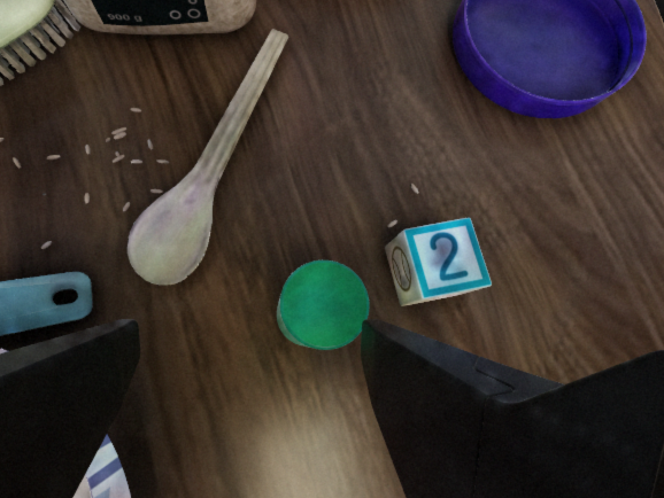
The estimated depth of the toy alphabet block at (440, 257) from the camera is 6.8 in.
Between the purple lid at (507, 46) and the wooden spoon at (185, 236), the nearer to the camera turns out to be the wooden spoon.
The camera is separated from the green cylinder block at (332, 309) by 5.1 in.
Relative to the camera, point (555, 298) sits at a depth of 8.2 in.
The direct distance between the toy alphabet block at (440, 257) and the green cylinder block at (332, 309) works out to 2.4 in.
